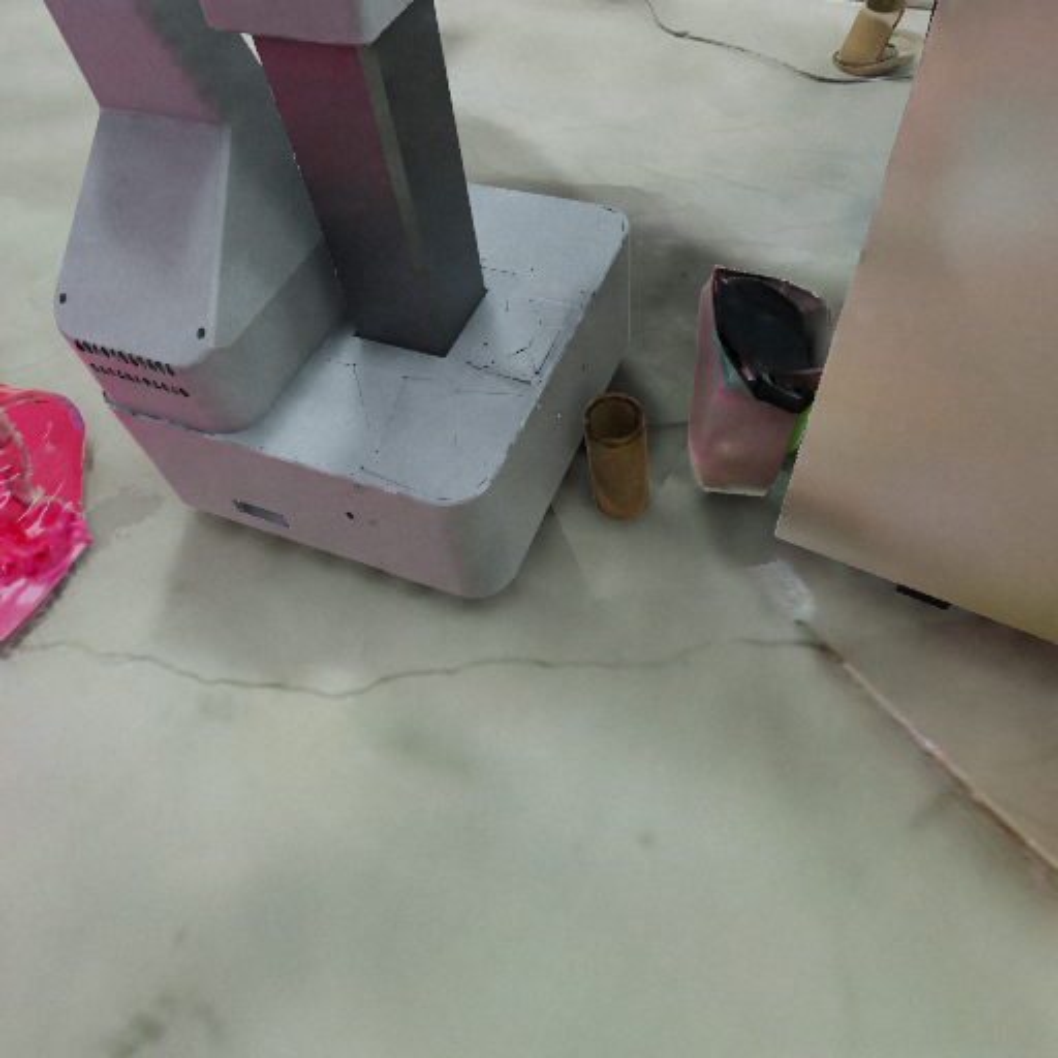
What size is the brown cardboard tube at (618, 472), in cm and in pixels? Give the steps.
Real size ≈ 16.9 cm
Edges: (611, 392), (623, 520)
Apparent size = √((623 − 611)² + (520 − 392)²) = 129 px
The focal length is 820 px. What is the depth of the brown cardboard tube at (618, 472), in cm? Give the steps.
Depth = focal length × real size / apparent size = 820 × 16.9 / 129 = 107.4 cm
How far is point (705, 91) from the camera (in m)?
1.63
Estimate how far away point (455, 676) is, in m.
0.97
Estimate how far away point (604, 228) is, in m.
1.02
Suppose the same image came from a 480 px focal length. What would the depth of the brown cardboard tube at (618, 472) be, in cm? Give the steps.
Depth = focal length × real size / apparent size = 480 × 16.9 / 129 = 62.9 cm
